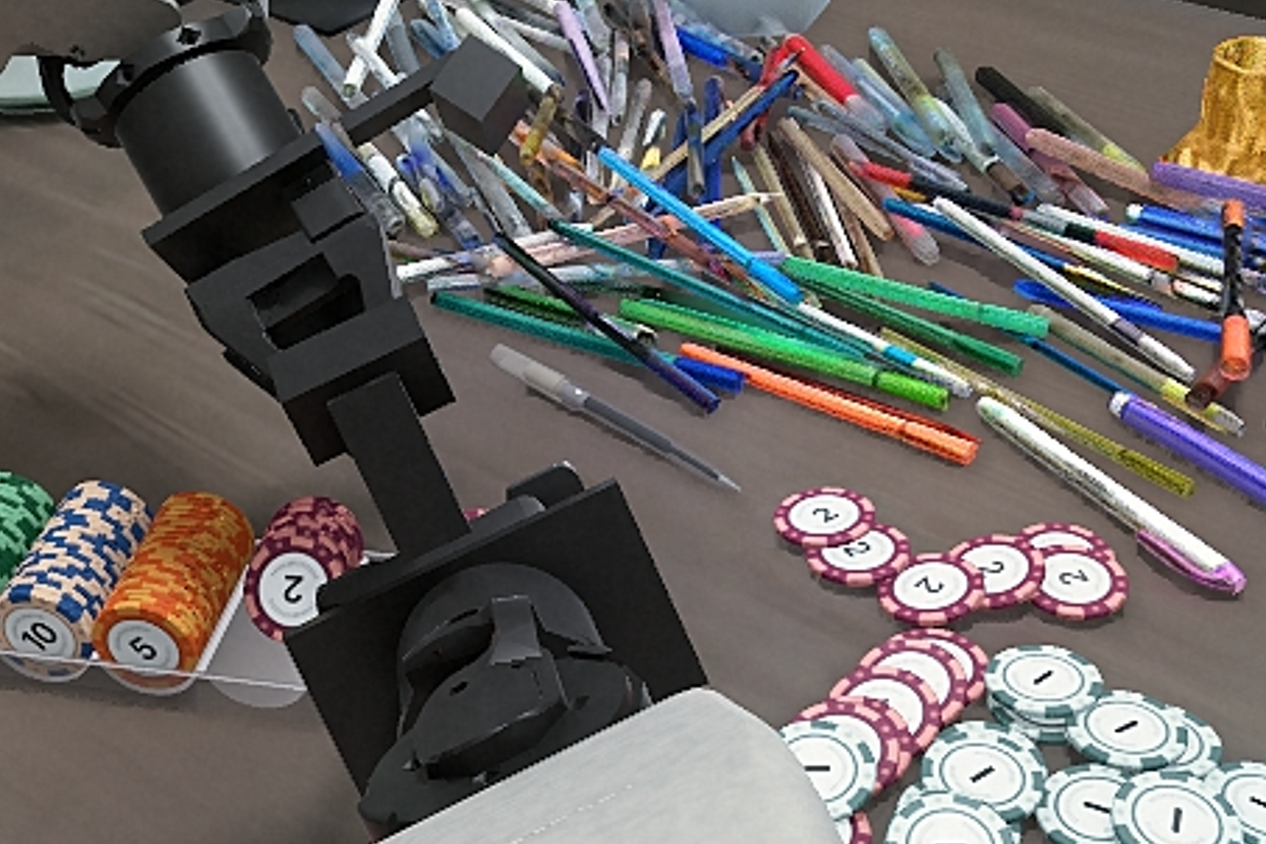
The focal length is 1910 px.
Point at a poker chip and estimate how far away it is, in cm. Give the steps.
Pixel: (934, 666)
Endpoints: (881, 645), (964, 704)
Apparent size = √((964 − 881)² + (704 − 645)²) = 102 px
Physical size ≈ 3.6 cm
Distance from the camera = focal length × physical size ÷ apparent size = 1910 × 3.6 ÷ 102 = 67.4 cm
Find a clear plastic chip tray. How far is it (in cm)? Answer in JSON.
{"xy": [250, 686], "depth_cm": 67.2}
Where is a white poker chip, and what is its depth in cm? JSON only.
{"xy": [1161, 809], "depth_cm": 60.5}
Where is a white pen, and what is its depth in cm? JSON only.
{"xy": [1180, 551], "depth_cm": 72.1}
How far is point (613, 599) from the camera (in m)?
0.535
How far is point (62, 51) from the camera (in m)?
0.661
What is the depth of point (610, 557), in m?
0.533
